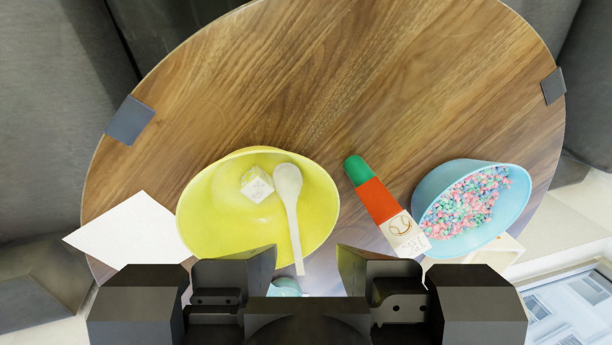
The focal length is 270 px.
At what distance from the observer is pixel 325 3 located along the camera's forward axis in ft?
0.818

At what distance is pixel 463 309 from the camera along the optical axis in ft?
0.355

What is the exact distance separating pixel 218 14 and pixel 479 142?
1.115 metres

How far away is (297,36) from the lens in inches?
10.21

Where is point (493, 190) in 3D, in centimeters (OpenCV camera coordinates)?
(27.4, 2.7, 39.0)

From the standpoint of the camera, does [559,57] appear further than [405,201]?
Yes

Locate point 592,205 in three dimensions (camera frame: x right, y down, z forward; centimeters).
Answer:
(139.4, 16.1, 129.9)

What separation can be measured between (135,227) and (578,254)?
1664 mm

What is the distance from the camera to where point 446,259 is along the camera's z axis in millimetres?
476

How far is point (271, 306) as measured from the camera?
0.104 meters

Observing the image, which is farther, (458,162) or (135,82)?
(135,82)

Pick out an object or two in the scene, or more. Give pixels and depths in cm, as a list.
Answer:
- orange block [374, 200]: 27.6 cm
- white block [252, 184]: 30.2 cm
- white spoon [284, 175]: 33.6 cm
- blue bowl [428, 190]: 36.1 cm
- green block [352, 168]: 33.3 cm

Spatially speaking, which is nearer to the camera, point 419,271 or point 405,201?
point 419,271

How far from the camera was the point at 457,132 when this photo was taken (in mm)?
370

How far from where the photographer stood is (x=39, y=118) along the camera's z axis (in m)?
0.815

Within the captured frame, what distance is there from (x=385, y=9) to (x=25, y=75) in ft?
3.293

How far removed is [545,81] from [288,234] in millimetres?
396

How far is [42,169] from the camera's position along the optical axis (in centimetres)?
89.3
